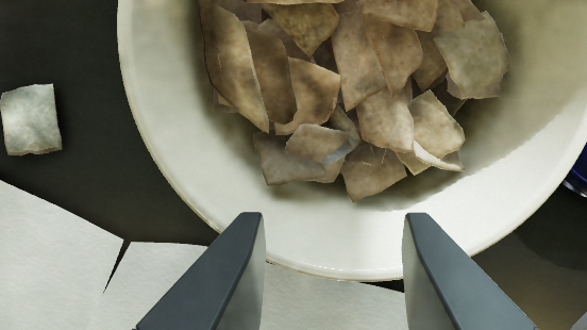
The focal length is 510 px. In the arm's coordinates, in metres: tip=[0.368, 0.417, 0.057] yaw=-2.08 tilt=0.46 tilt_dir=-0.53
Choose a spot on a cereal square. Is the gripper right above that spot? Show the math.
Cereal square: at (23, 105)
Where the gripper would land: (329, 179)
Gap right in the picture ≈ -0.106 m
Gap up in the picture ≈ 0.024 m
Picture right, in the arm's axes = (cos(yaw), sin(yaw)) = (cos(-2.08), sin(-2.08)) = (-0.487, -0.873)
Picture up, in the arm's axes = (-sin(yaw), cos(yaw)) = (0.873, -0.487)
Move = gap right · picture right + gap up · picture up = -0.106 · (-0.487, -0.873) + 0.024 · (0.873, -0.487) = (0.073, 0.081) m
New position = tip + move = (0.368, 0.417) + (0.073, 0.081) = (0.441, 0.498) m
Length of the move = √(0.073² + 0.081²) = 0.109 m
Lined up (within 0.02 m)? 0.109 ≥ 0.02, so no
